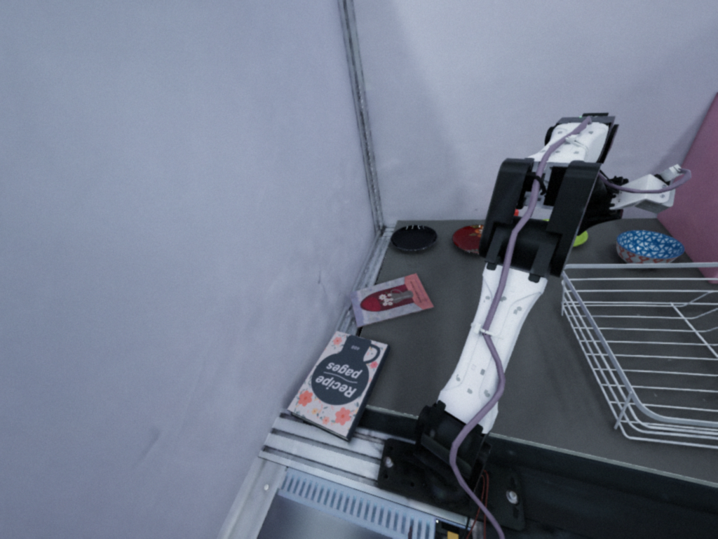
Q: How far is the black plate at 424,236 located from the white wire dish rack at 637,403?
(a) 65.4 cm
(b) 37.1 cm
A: (a) 65.4 cm
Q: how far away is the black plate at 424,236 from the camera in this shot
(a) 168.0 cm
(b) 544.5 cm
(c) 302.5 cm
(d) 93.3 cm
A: (d) 93.3 cm
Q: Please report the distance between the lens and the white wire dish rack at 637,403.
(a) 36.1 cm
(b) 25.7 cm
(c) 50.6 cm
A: (a) 36.1 cm
